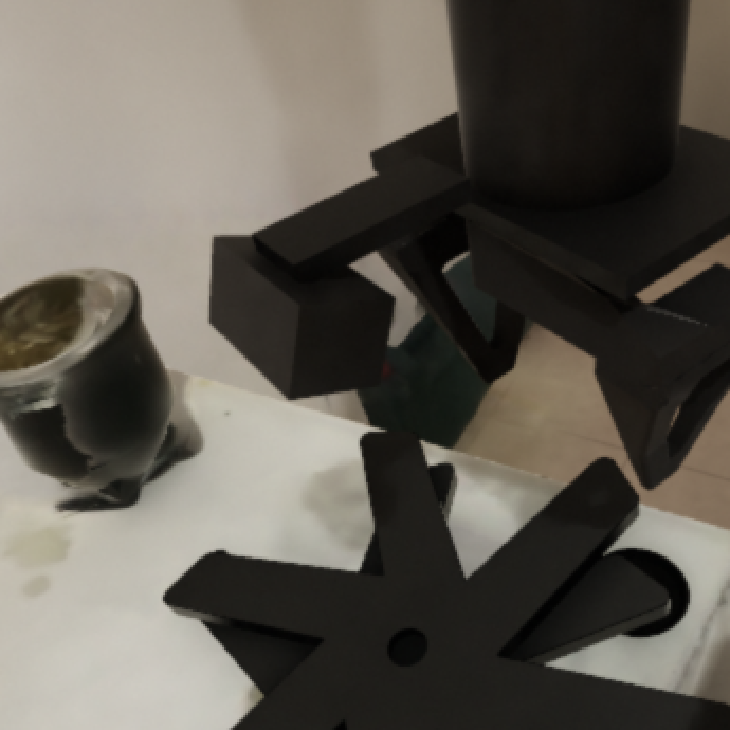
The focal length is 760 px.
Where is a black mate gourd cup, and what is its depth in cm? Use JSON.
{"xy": [34, 348], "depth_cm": 39.7}
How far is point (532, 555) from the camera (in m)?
0.321
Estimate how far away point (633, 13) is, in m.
0.158
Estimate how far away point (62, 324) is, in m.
0.409
